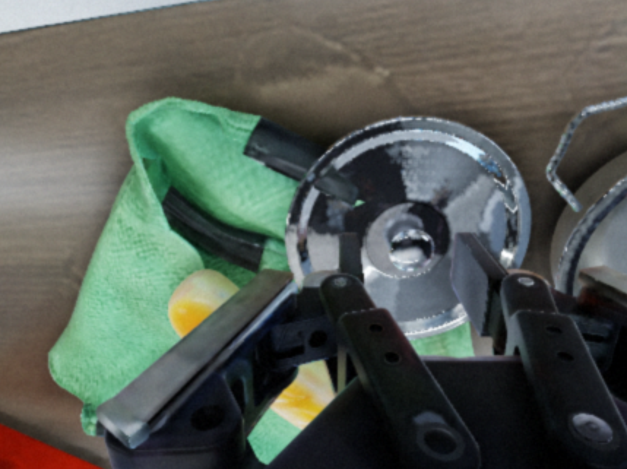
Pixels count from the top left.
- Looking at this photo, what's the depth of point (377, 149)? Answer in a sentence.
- The camera is 6 inches from point (377, 149).
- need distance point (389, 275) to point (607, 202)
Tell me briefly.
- roughly 3 inches
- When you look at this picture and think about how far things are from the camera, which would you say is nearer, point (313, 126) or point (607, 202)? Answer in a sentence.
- It's point (607, 202).
